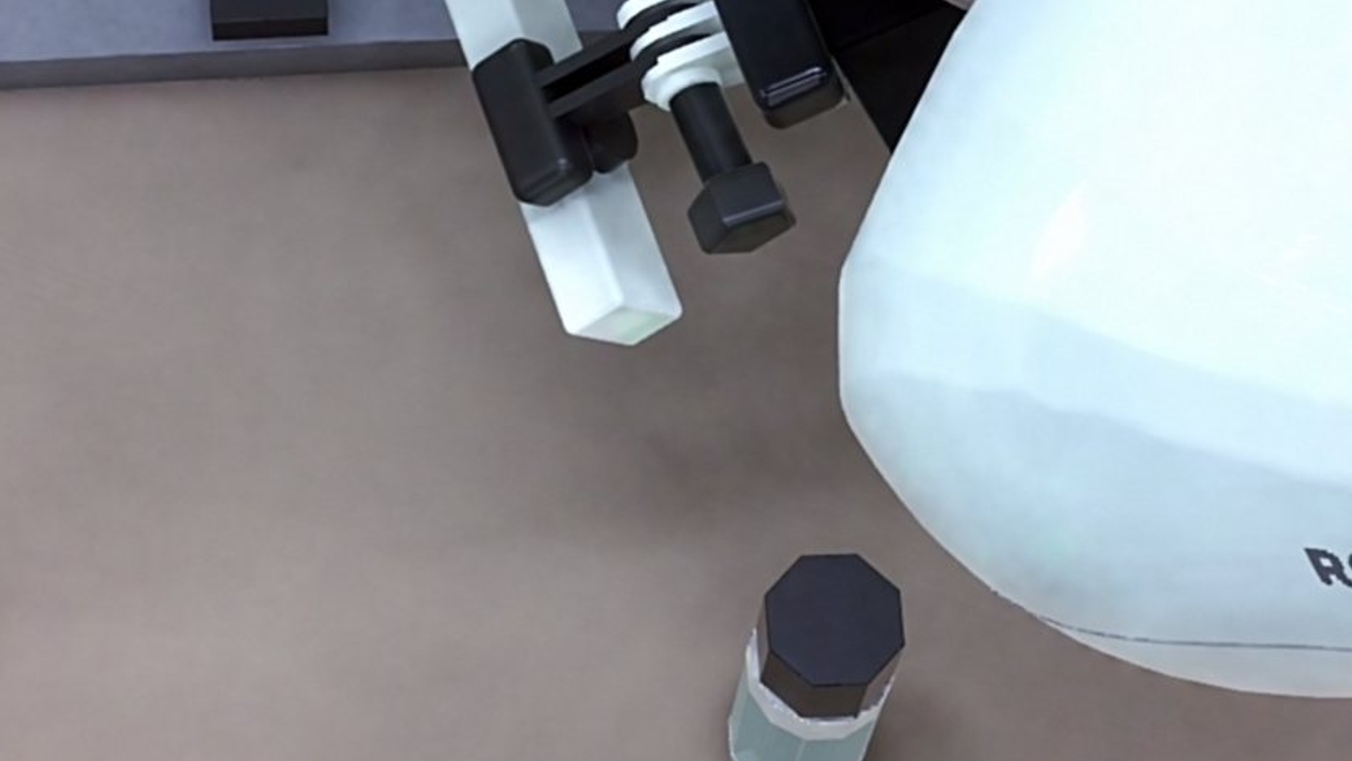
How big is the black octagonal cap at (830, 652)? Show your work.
Real size ≈ 3.0 cm
Edge pixels: (827, 554), (833, 716)
Size in pixels = √((833 − 827)² + (716 − 554)²) = 162 px
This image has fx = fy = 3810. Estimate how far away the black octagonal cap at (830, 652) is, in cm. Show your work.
Distance = focal length × real size / size in pixels = 3810 × 3.0 / 162 = 70.6 cm
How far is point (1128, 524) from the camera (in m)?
0.437
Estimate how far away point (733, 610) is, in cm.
74.8
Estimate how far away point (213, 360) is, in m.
0.770
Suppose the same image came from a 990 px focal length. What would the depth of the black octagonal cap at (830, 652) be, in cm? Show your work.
Distance = focal length × real size / size in pixels = 990 × 3.0 / 162 = 18.3 cm
